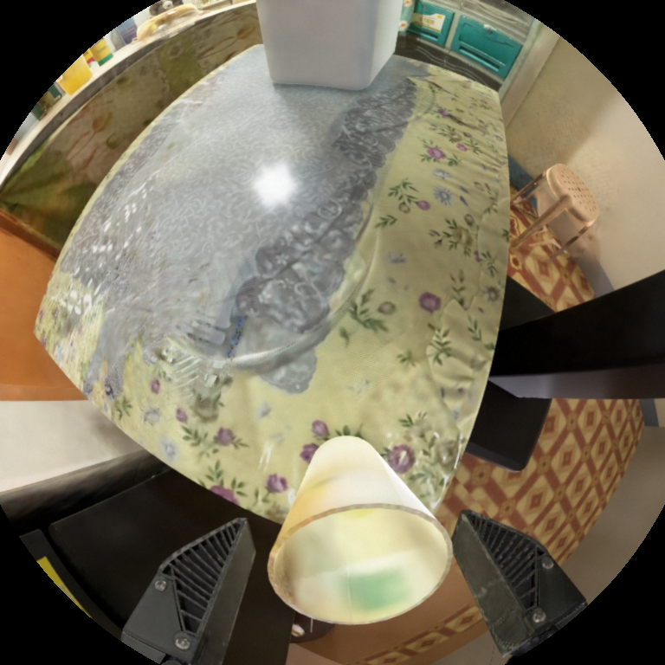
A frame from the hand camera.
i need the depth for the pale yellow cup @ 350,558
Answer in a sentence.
The pale yellow cup @ 350,558 appears at a camera distance of 4.0 inches.
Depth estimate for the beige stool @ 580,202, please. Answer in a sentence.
From where the picture was taken, the beige stool @ 580,202 is about 22.9 inches away.
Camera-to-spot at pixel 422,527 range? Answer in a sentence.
The range from the camera to the spot at pixel 422,527 is 3.5 inches.
